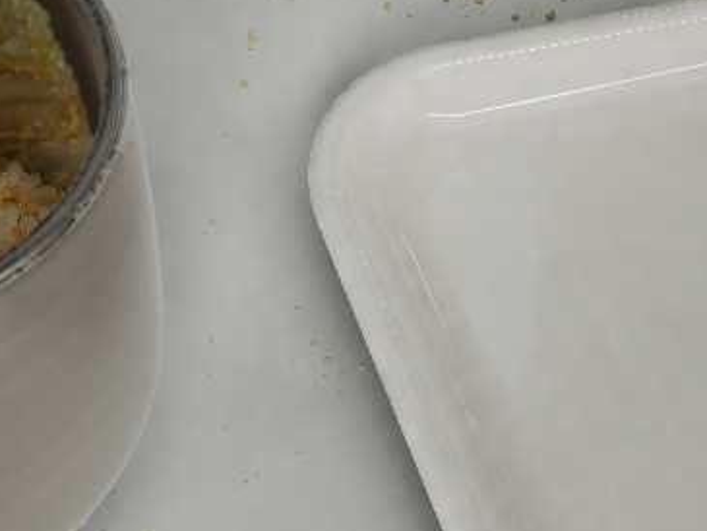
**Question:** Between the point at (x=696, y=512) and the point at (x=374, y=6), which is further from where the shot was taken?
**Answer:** The point at (x=374, y=6).

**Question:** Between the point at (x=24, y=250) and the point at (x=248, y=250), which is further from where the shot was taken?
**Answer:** The point at (x=248, y=250).

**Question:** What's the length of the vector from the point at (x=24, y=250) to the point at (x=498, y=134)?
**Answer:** 5.1 inches.

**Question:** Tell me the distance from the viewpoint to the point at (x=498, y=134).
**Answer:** 10.3 inches.

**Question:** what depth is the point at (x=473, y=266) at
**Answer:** 9.6 inches.

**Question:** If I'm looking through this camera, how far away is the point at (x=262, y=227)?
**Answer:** 9.8 inches.

